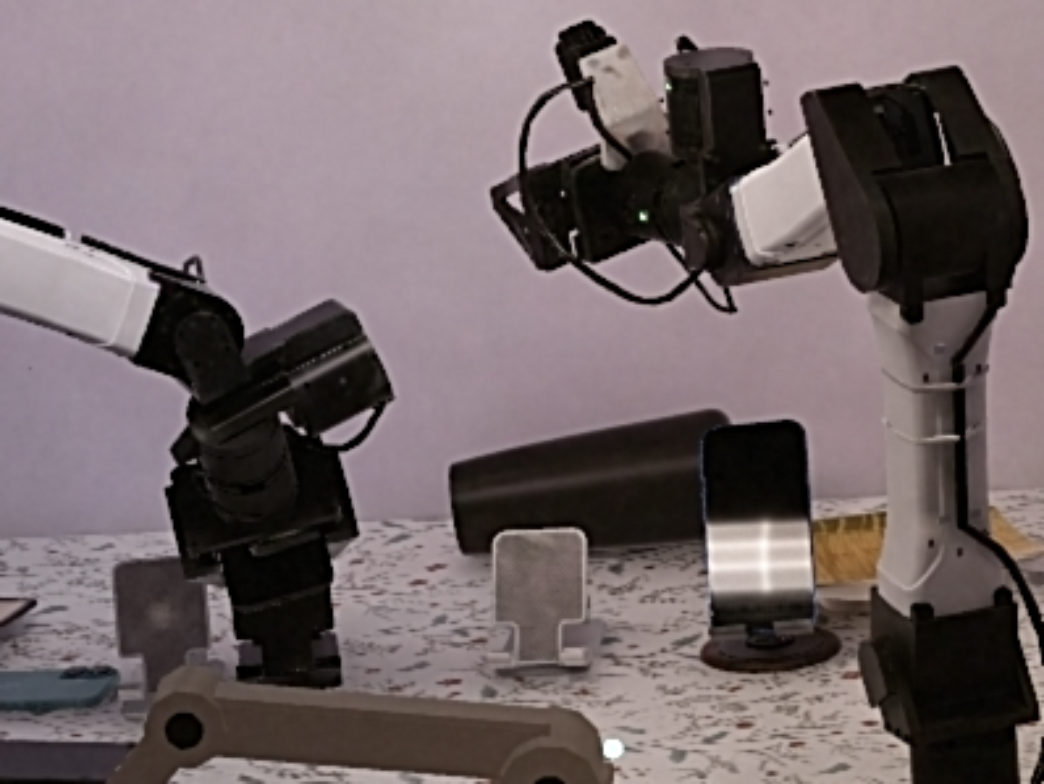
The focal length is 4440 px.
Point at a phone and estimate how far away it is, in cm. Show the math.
Location: (754, 470)
Edge pixels: (752, 422), (764, 634)
Apparent size = sqrt((764 - 752)^2 + (634 - 422)^2) = 212 px
True size ≈ 14.9 cm
Distance from the camera = focal length * true size / apparent size = 4440 * 14.9 / 212 = 312.1 cm
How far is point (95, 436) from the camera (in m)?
3.514
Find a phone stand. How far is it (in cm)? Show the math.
Location: (801, 641)
Edge pixels: (700, 653), (841, 641)
Apparent size = sqrt((841 - 700)^2 + (653 - 641)^2) = 142 px
True size ≈ 9.6 cm
Distance from the camera = focal length * true size / apparent size = 4440 * 9.6 / 142 = 300.2 cm
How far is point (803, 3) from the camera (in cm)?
328.8
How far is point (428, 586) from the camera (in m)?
3.285
